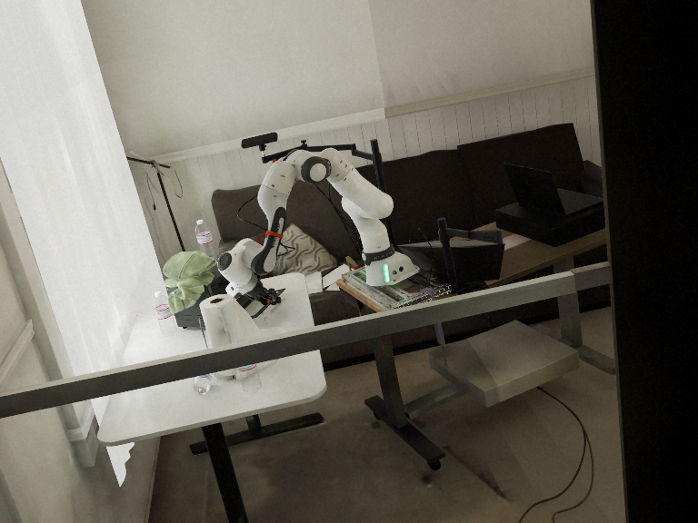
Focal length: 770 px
what is distance of the green towel seen at (190, 271) to the camera
A rough figure will do. Don't use digits.
Three hundred eighteen centimetres.
distance from camera to the point at (242, 312)? A rough figure will do. Don't use digits.
Two hundred seventy-eight centimetres.
is the water bottle seen at (248, 378) behind the point at (612, 201) depth-wise
Yes.
Is it the point at (239, 277) or the point at (210, 96) that's closer to the camera?
The point at (239, 277).
camera to the point at (558, 334) distance pls
A rough figure will do. Don't use digits.
Three hundred ninety centimetres.
How far off is the water bottle seen at (248, 378) from the green towel seen at (190, 271)? A rough figure will do. Don't use digits.
Seventy-two centimetres.
Can you tell how far the point at (561, 357) is from the camera? A rough figure will do. Don't use digits.
Three hundred forty-five centimetres.
